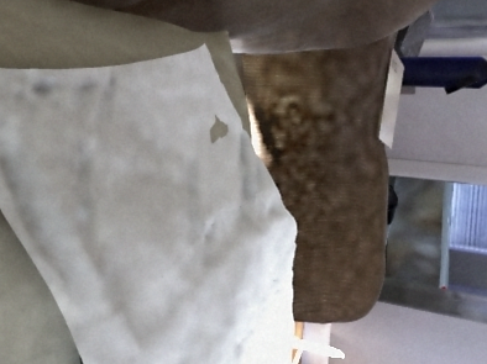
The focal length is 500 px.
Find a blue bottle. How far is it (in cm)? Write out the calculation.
Position in the image: (439, 68)
Edge pixels: (460, 57), (460, 90)
Apparent size = 90 - 57 = 33 px
True size ~ 9.0 cm
Distance from the camera = focal length * true size / apparent size = 500 * 9.0 / 33 = 136.4 cm
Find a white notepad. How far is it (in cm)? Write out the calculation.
Position in the image: (389, 112)
Edge pixels: (383, 144), (397, 55)
Apparent size = sqrt((397 - 383)**2 + (144 - 55)**2) = 90 px
True size ~ 19.3 cm
Distance from the camera = focal length * true size / apparent size = 500 * 19.3 / 90 = 107.2 cm
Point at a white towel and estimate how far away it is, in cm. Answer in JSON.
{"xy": [142, 186], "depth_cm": 23.9}
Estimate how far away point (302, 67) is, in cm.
95.5
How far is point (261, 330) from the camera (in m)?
0.331
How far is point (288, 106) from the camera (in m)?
0.980
